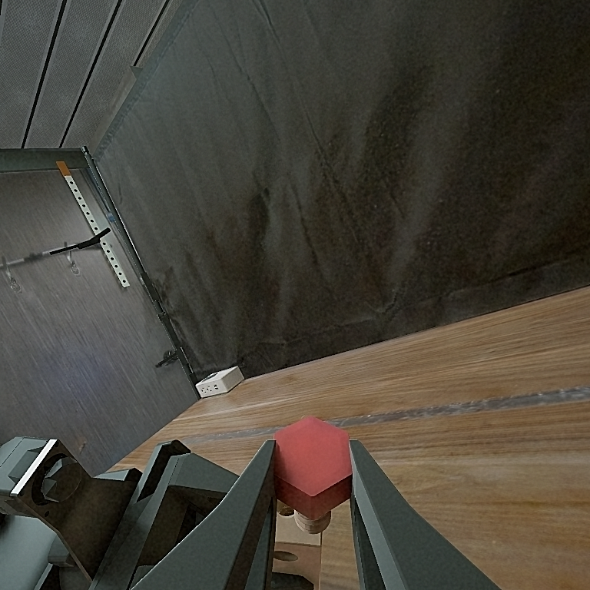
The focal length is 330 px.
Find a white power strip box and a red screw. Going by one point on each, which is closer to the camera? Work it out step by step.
White power strip box: at (219, 379), depth: about 91.8 cm
Red screw: at (311, 478), depth: about 8.8 cm
Depths: 8.8 < 91.8
Answer: red screw
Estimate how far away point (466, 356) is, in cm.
46.5
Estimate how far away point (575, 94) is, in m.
0.44
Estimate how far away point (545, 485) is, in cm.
23.7
